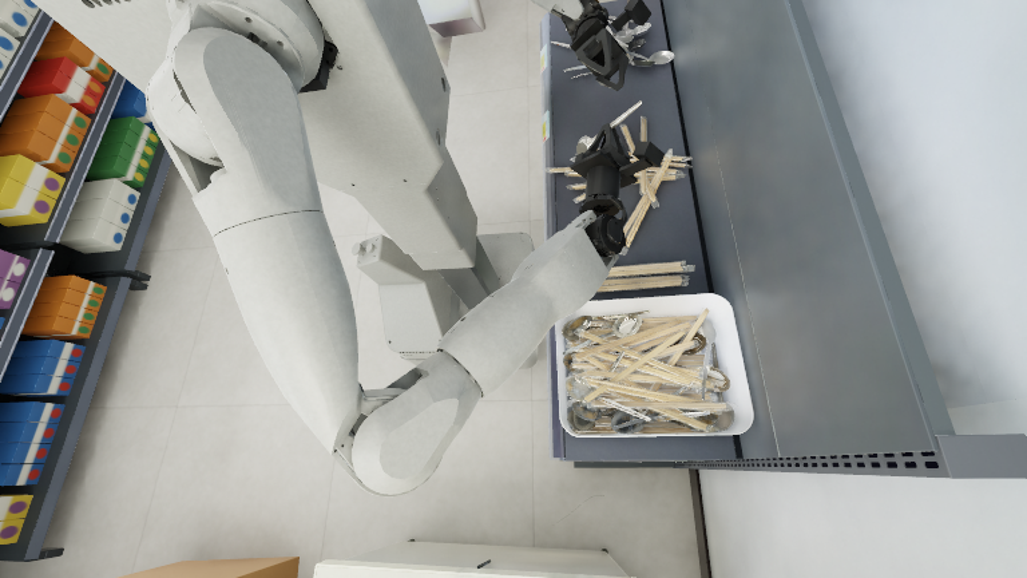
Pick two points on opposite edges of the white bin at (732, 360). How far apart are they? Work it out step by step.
Real span ≈ 32.0 cm
Edge pixels: (557, 371), (743, 362)
Apparent span = √((743 - 557)² + (371 - 362)²) = 186 px
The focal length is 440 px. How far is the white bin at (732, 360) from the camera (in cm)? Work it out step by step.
Depth = focal length × real span / apparent span = 440 × 32.0 / 186 = 75.7 cm
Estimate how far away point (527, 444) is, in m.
1.648
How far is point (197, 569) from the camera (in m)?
1.517
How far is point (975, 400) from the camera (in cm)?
39.2
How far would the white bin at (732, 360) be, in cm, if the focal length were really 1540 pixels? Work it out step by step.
Depth = focal length × real span / apparent span = 1540 × 32.0 / 186 = 264.9 cm
